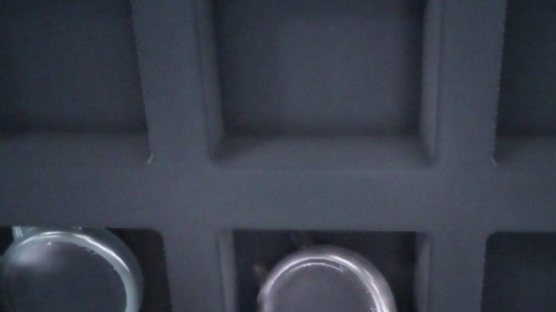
Depth of pixel column 87, row 306 from the viewer, in centimeters?
19.5
What distance is pixel column 394, row 307 from the camera at, in centimeters?
18.0
Where along the depth axis is pixel column 518, row 149, counting from the camera, in centimeters?
17.4
Camera distance of pixel column 366, row 280, in centimeters?
17.9
Camera distance of pixel column 144, row 193, in centimeters?
16.8
Depth to pixel column 305, row 107, please. Use centimeters.
18.4
Find the depth of pixel column 192, row 194. Use centimeters.
16.7
